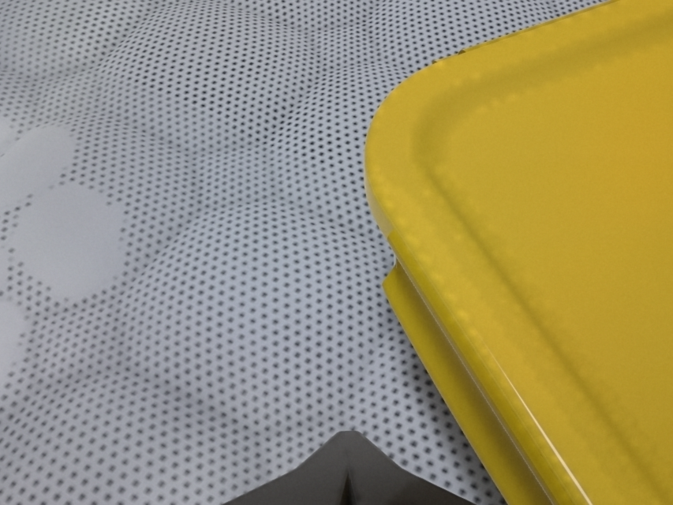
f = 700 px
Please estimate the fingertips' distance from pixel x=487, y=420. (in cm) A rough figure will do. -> The distance from the fingertips to pixel x=487, y=420 is 3 centimeters.
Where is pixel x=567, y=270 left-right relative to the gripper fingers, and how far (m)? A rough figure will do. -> For the fingers to line up with pixel x=567, y=270, the hand should shift 0.04 meters right.
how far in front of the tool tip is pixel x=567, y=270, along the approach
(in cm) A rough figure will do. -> Pixel x=567, y=270 lies ahead of the gripper tips, along the gripper axis, by 2 centimeters.
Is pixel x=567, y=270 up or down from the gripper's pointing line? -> To aim directly at pixel x=567, y=270, the end effector must shift, in its own frame, up.
